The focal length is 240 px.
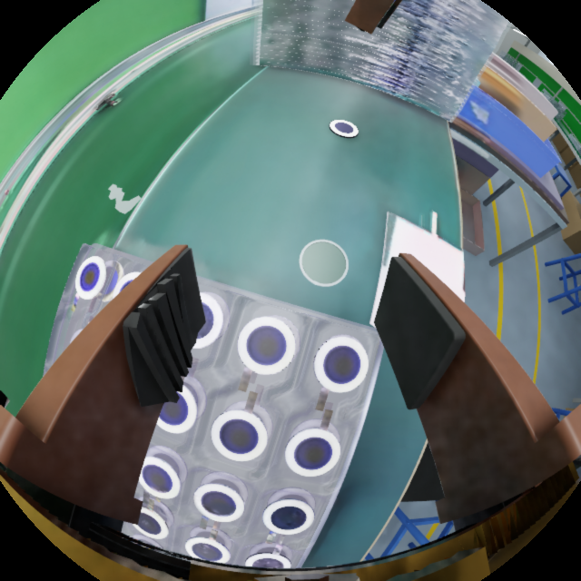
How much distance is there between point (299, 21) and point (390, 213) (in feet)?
1.28

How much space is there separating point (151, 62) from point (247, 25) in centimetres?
41.4

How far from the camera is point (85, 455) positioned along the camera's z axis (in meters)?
0.02

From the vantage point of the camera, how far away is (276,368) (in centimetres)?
16.3

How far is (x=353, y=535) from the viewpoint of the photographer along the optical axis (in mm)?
150

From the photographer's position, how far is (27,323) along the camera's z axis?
17.6 centimetres

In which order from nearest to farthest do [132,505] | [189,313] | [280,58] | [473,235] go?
[132,505] → [189,313] → [280,58] → [473,235]

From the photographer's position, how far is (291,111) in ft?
0.93

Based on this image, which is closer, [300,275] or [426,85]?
[300,275]

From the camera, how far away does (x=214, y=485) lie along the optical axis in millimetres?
135

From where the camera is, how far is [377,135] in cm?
28.1

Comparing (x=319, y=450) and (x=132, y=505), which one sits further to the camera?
(x=319, y=450)

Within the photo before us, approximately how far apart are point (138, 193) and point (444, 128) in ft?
1.71

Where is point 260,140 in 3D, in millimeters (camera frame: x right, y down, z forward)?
(-38, -190, 260)

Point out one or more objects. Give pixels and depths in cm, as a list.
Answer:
- round disc component (341,374): 16.5 cm
- clear plastic pocket tray (251,478): 13.7 cm
- rail (81,120): 25.6 cm

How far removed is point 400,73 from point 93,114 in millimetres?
616

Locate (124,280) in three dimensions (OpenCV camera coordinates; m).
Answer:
(-0.141, -0.008, 0.170)

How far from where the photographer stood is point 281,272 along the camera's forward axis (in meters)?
0.22
